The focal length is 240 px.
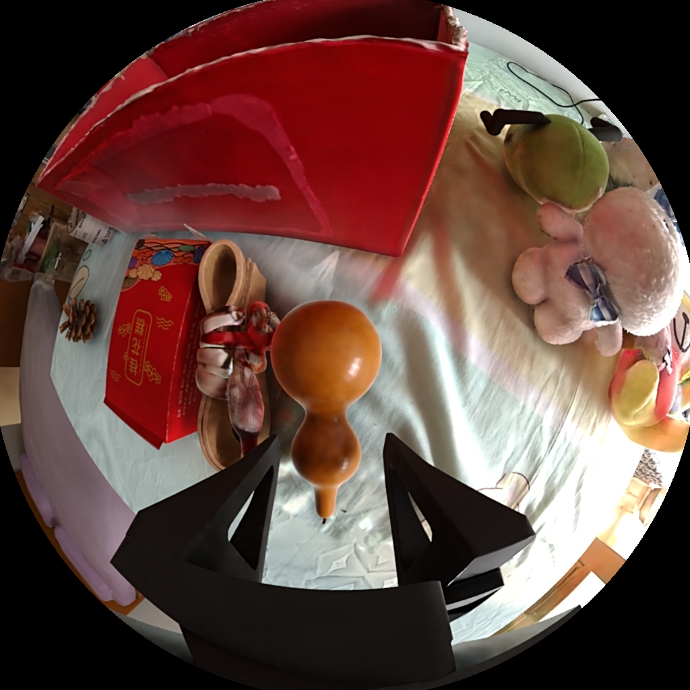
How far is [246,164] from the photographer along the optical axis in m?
0.072

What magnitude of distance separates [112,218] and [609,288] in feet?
1.122

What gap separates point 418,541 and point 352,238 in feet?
0.494

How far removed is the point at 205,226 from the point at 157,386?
0.114 metres

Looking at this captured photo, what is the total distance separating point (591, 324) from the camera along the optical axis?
0.090 meters

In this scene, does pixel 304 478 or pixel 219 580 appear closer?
pixel 219 580

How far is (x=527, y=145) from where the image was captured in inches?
3.04

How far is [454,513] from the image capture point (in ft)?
0.144

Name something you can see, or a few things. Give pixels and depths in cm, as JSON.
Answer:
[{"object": "brown pine cone", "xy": [84, 326], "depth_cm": 14.9}, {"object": "large red cardboard box", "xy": [286, 118], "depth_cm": 4.9}, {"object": "orange gourd", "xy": [319, 370], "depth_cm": 9.1}, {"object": "beige folded strap", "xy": [236, 358], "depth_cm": 10.6}, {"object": "green plush toy", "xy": [550, 162], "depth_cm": 6.8}]

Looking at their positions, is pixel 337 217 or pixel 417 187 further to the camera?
pixel 337 217

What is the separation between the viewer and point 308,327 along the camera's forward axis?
0.306 ft

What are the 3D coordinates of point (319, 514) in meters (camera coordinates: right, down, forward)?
(-0.015, 0.101, 0.121)

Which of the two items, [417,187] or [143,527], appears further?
[417,187]

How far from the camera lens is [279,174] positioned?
0.256 ft

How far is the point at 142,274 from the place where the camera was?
114 millimetres

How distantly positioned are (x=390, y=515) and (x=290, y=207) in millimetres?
149

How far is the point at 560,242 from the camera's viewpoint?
91 mm

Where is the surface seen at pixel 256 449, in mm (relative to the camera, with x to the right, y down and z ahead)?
(-35, 41, 86)
